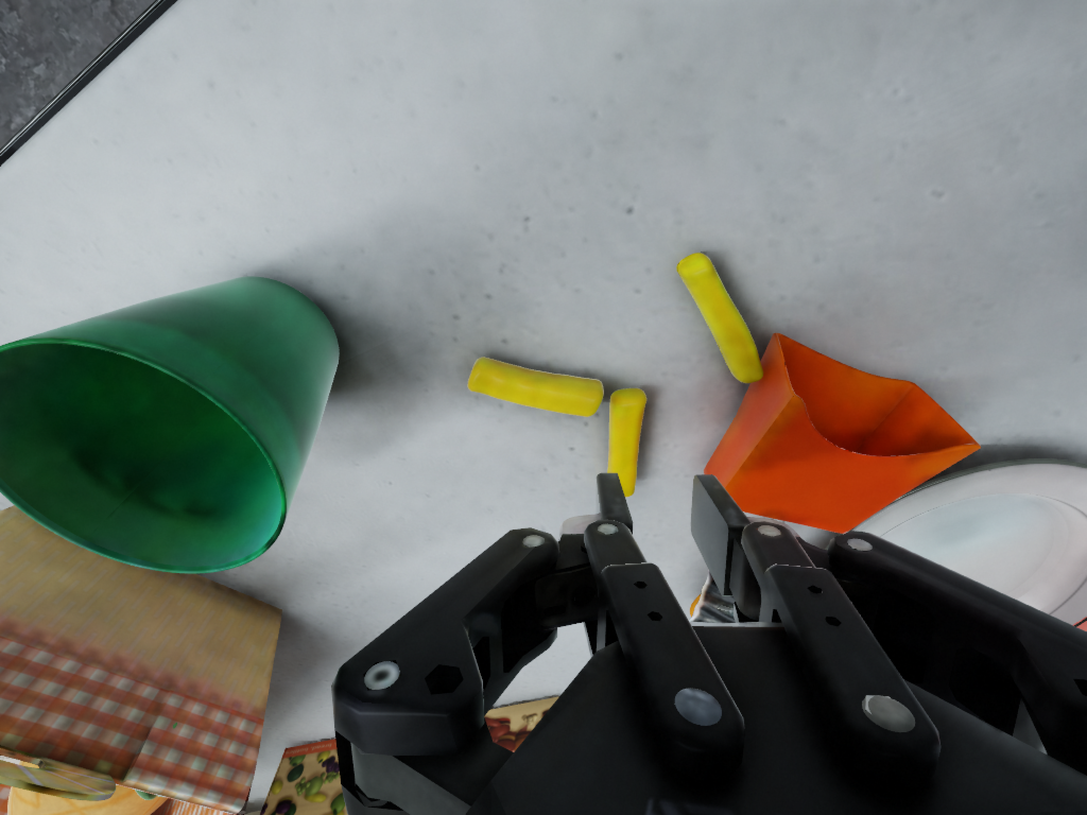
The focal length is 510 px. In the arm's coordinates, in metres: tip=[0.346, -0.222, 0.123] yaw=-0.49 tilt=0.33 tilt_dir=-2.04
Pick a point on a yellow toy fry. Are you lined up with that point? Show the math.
Yellow toy fry: at (726, 332)
Going straight down, the gripper lands at: (636, 425)
Offset right in the picture ≈ 0.031 m
Offset up in the picture ≈ 0.039 m
Picture right, in the arm's axes = (cos(yaw), sin(yaw)) = (cos(-0.49), sin(-0.49)) = (0.882, -0.471)
Picture up, in the arm's axes = (-sin(yaw), cos(yaw)) = (0.471, 0.882)
Move = offset right · picture right + offset up · picture up = 0.031 · (0.882, -0.471) + 0.039 · (0.471, 0.882) = (0.046, 0.020) m
Target = tip + move = (0.346, -0.222) + (0.046, 0.020) = (0.392, -0.202) m
Length of the move = √(0.046² + 0.020²) = 0.050 m
Lined up (within 0.02 m)? 0.050 ≥ 0.02, so no
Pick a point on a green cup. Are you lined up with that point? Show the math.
Green cup: at (195, 411)
Going straight down, the gripper lands at: (636, 425)
Offset right in the picture ≈ -0.167 m
Offset up in the picture ≈ 0.018 m
Picture right, in the arm's axes = (cos(yaw), sin(yaw)) = (cos(-0.49), sin(-0.49)) = (0.882, -0.471)
Picture up, in the arm's axes = (-sin(yaw), cos(yaw)) = (0.471, 0.882)
Move = offset right · picture right + offset up · picture up = -0.167 · (0.882, -0.471) + 0.018 · (0.471, 0.882) = (-0.139, 0.095) m
Target = tip + move = (0.346, -0.222) + (-0.139, 0.095) = (0.207, -0.127) m
Length of the move = √((-0.139)² + 0.095²) = 0.168 m
Lined up (within 0.02 m)? 0.168 ≥ 0.02, so no
